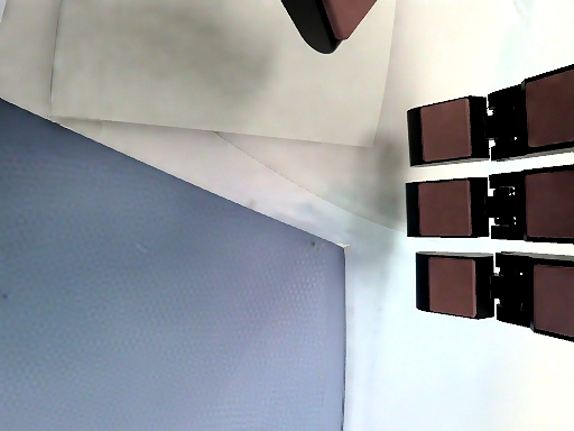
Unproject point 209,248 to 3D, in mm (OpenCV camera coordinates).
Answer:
(-38, 16, 163)

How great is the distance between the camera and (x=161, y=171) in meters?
0.151

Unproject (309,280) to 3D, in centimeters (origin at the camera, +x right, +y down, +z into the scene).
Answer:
(1.3, 3.6, 18.3)

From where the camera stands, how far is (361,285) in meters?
0.190

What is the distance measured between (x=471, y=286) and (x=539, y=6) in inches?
7.09

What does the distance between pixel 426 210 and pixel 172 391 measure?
15.3cm

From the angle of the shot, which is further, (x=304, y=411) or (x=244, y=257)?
(x=304, y=411)

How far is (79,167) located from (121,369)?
96mm

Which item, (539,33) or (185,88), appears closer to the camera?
(185,88)

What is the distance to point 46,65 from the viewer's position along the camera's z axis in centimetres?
12.9

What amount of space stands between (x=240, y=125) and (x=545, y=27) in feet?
0.649

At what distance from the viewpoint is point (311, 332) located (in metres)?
0.189

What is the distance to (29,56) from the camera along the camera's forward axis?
127mm

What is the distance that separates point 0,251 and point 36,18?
9.3 centimetres

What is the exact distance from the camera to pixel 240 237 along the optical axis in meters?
0.167

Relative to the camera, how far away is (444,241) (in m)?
0.203

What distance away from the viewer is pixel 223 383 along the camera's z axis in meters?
0.177

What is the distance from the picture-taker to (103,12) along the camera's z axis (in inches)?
4.63

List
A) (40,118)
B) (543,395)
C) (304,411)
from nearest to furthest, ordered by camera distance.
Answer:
(40,118) < (304,411) < (543,395)

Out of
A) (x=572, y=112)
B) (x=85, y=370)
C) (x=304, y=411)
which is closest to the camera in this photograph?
(x=572, y=112)

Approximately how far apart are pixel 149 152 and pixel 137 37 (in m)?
0.044

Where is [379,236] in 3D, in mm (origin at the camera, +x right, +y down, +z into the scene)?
(52, 12, 188)

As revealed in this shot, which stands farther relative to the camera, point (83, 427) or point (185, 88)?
point (83, 427)
